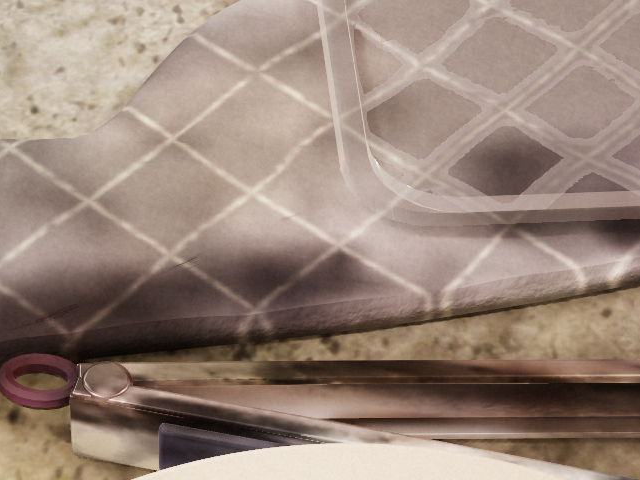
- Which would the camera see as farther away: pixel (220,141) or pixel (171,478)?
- pixel (220,141)
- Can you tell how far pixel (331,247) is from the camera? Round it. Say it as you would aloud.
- sixty-three centimetres
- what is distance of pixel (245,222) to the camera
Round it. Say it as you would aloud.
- sixty-four centimetres
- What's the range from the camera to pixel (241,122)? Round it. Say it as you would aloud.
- sixty-six centimetres
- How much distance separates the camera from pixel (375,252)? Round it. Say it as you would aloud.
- sixty-three centimetres
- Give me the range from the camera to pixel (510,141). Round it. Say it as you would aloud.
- sixty-six centimetres
